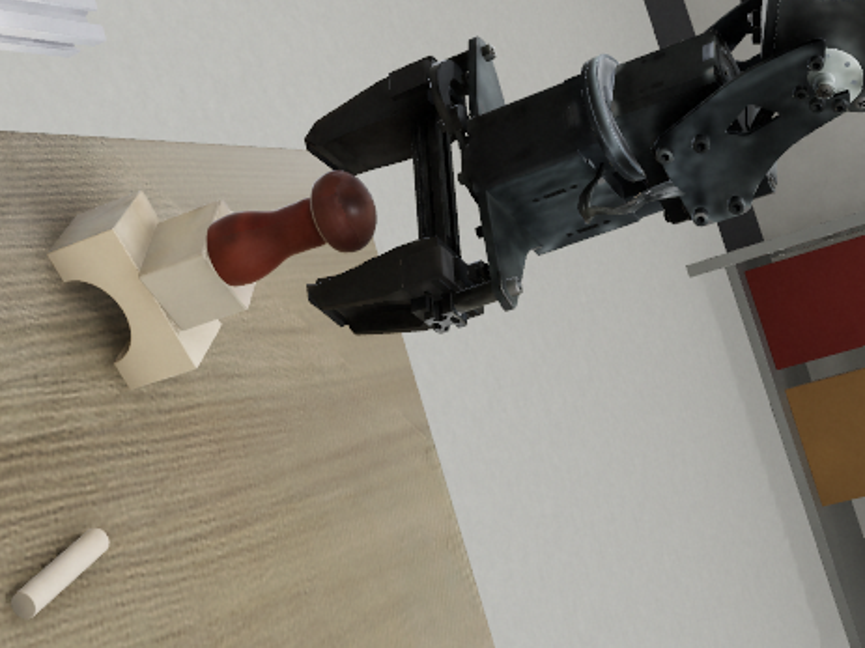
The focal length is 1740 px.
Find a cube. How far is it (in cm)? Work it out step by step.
Location: (180, 253)
Edge pixels: (175, 216), (210, 320)
Apparent size = sqrt((210 - 175)^2 + (320 - 216)^2) = 110 px
Physical size ≈ 4.0 cm
Distance = focal length * physical size / apparent size = 1740 * 4.0 / 110 = 63.3 cm
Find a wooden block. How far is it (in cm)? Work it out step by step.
Location: (118, 226)
Edge pixels: (87, 211), (182, 373)
Apparent size = sqrt((182 - 87)^2 + (373 - 211)^2) = 188 px
Physical size ≈ 6.7 cm
Distance = focal length * physical size / apparent size = 1740 * 6.7 / 188 = 62.0 cm
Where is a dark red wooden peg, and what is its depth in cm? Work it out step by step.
Location: (255, 254)
Edge pixels: (209, 255), (373, 201)
Apparent size = sqrt((373 - 209)^2 + (255 - 201)^2) = 173 px
Physical size ≈ 5.9 cm
Distance = focal length * physical size / apparent size = 1740 * 5.9 / 173 = 59.3 cm
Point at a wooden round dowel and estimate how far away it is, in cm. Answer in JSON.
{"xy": [42, 583], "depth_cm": 53.5}
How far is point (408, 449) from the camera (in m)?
0.81
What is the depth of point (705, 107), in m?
0.50
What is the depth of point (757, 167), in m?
0.50
